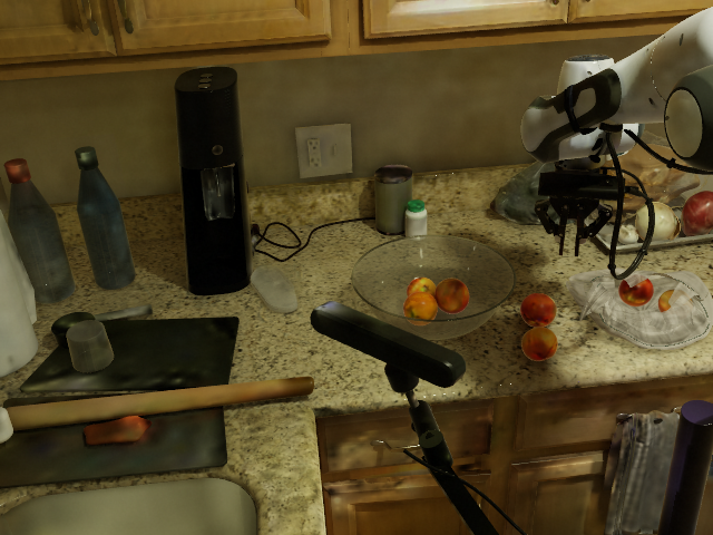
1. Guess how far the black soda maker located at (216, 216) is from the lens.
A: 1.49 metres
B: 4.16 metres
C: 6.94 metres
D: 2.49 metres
A
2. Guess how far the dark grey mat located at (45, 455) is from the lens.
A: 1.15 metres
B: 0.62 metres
A
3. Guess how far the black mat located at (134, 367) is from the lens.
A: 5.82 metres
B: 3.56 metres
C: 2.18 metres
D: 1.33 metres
D
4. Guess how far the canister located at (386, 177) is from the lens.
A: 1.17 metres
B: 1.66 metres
B
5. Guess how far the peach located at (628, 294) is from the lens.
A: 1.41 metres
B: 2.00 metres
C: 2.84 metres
A
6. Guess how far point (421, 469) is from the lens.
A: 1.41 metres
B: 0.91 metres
A
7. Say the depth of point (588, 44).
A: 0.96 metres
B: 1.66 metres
B
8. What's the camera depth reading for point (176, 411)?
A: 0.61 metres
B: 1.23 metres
B
